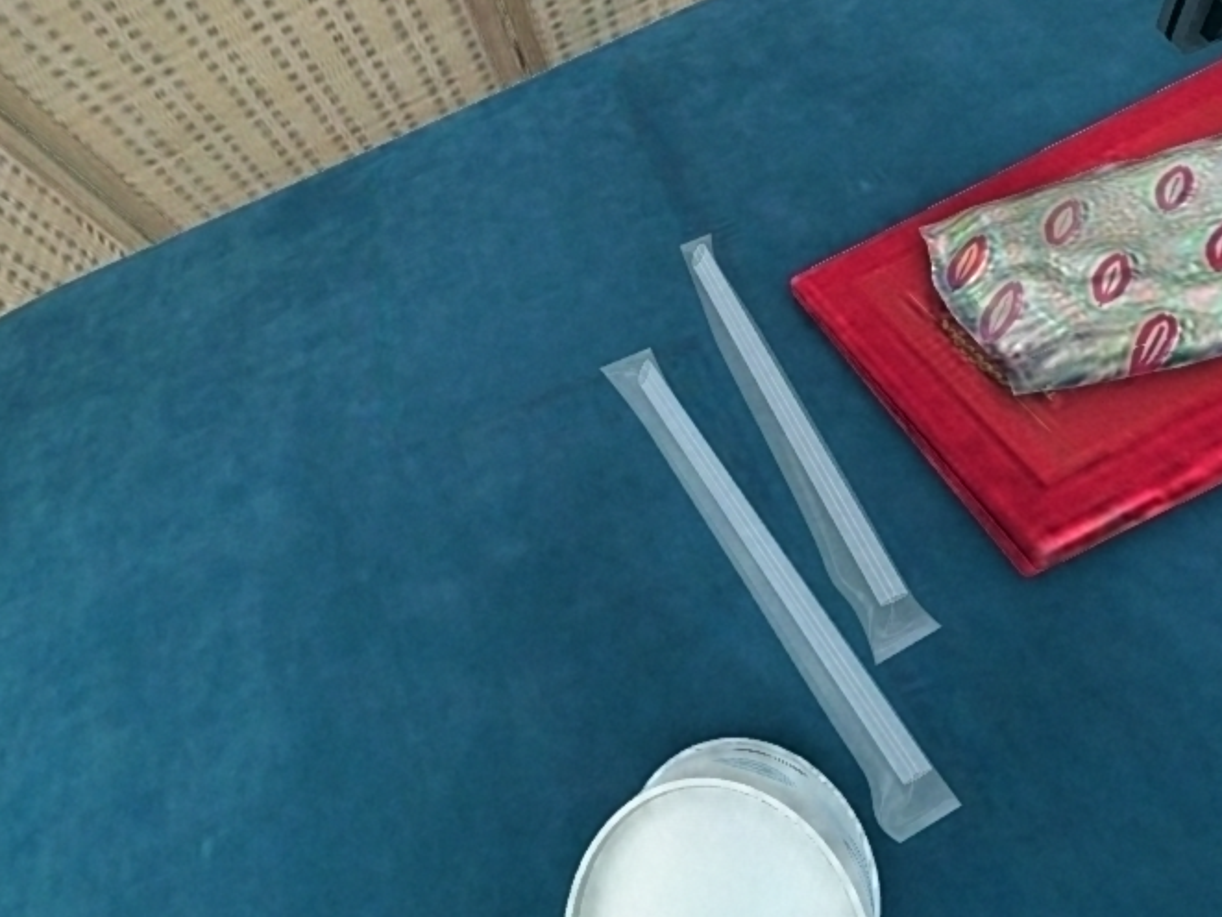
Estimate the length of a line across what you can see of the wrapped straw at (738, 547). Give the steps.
Physical size ≈ 21.0 cm
Endpoints: (612, 362), (927, 825)
Size in the image = √((927 − 612)² + (825 − 362)²) = 560 px
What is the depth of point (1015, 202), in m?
0.234
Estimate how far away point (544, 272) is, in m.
0.323
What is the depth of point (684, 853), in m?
0.108
